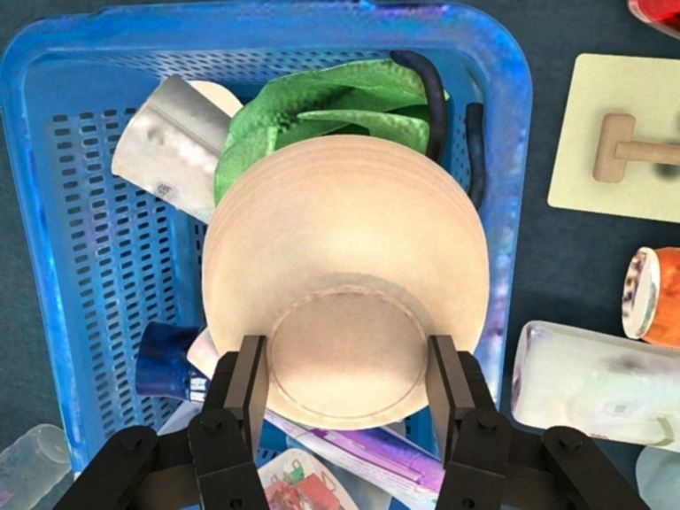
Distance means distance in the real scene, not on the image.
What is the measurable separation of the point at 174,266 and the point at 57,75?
0.157m

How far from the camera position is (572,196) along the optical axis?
1.101 feet

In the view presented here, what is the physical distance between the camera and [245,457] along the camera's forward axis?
0.422ft

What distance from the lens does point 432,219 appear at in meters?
0.184

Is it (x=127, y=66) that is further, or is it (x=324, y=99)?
(x=127, y=66)

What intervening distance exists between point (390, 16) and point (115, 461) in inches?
7.73

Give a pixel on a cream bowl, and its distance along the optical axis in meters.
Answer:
[358,241], 0.173 meters

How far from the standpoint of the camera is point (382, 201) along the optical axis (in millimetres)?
180

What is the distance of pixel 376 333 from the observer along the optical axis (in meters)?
0.178

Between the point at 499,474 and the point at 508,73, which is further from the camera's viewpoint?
the point at 508,73

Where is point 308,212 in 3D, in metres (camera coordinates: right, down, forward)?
(-0.010, -0.014, 0.178)

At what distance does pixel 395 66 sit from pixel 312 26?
0.040 meters

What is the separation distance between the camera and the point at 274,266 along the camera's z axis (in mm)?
176

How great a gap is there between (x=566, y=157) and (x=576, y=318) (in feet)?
0.346

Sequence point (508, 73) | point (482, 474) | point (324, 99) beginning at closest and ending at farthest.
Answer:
point (482, 474)
point (508, 73)
point (324, 99)

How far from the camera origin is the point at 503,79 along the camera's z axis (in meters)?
0.230

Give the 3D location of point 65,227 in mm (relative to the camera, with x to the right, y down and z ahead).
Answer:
(-164, -16, 333)

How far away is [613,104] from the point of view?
314 mm
